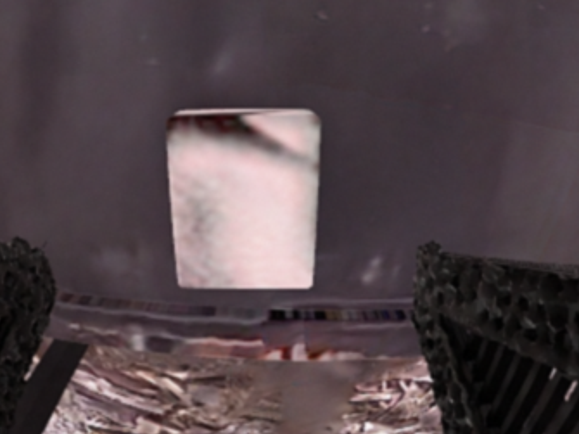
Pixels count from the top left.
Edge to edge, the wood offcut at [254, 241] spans 2 in.
